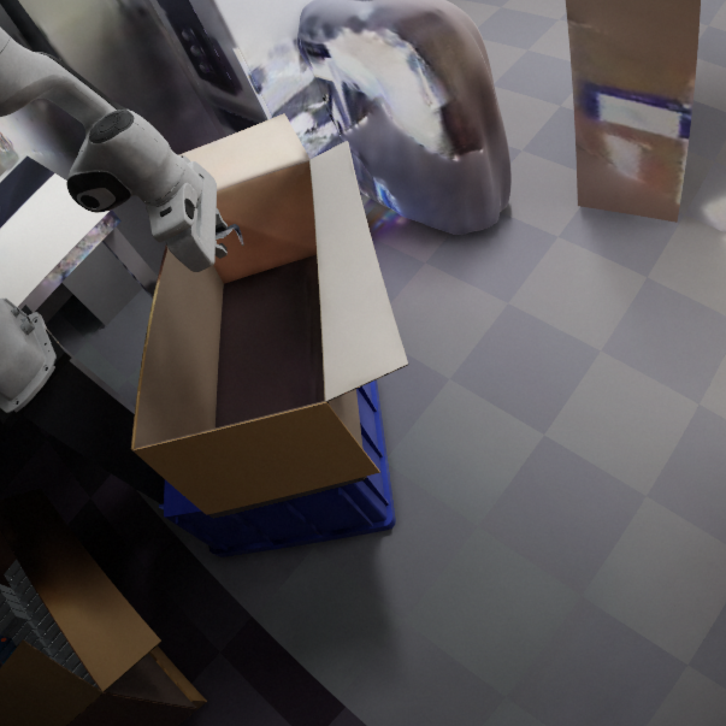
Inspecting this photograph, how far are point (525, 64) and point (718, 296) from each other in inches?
46.43

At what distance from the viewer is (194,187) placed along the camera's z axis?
0.90 metres

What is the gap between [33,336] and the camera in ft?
3.42

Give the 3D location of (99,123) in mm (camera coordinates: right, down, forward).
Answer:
(-372, -339, 800)

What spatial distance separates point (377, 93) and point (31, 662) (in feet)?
4.81

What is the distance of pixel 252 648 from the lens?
1343mm

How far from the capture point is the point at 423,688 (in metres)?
1.21

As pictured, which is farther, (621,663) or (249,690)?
(249,690)

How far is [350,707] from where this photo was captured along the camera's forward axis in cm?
122.0

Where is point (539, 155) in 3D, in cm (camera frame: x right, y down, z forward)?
(55.3, -64.4, 185.5)

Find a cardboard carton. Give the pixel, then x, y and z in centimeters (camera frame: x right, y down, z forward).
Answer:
(255, 424), at (-16.3, 9.3, 95.2)

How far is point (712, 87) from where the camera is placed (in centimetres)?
182.3

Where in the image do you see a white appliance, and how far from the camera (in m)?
(216, 12), 1.301 m

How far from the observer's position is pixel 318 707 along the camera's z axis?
4.057 feet

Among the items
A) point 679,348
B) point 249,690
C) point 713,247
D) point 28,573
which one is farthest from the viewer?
point 713,247

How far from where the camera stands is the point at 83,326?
6.688ft

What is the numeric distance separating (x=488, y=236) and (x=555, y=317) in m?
0.33

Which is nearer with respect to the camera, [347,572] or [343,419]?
[343,419]

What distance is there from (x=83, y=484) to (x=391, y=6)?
151.4 centimetres

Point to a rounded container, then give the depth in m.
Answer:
[434,111], 1.383 m
